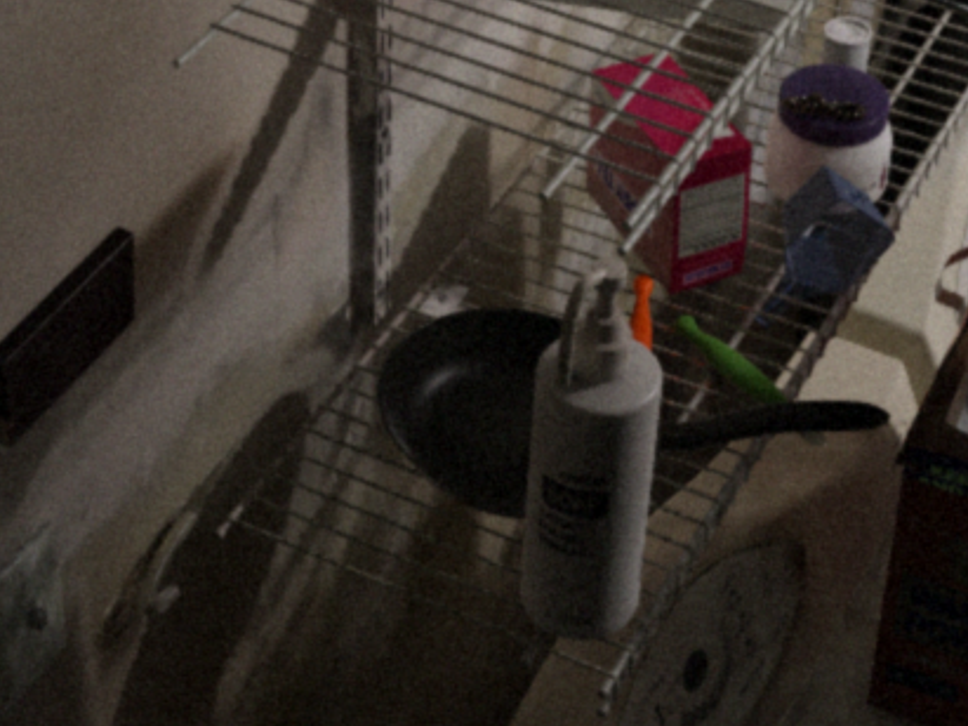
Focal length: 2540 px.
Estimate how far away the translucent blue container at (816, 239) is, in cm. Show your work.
Real span ≈ 9.5 cm
Edges: (782, 280), (866, 195)
Apparent span = √((866 − 782)² + (280 − 195)²) = 120 px
Depth = focal length × real span ÷ apparent span = 2540 × 9.5 ÷ 120 = 201.1 cm
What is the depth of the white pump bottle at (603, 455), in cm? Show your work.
Real span ≈ 7.9 cm
Edges: (530, 450), (654, 459)
Apparent span = √((654 − 530)² + (459 − 450)²) = 124 px
Depth = focal length × real span ÷ apparent span = 2540 × 7.9 ÷ 124 = 161.8 cm
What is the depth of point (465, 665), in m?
2.410
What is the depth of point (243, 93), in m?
1.666
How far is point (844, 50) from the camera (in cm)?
211.5
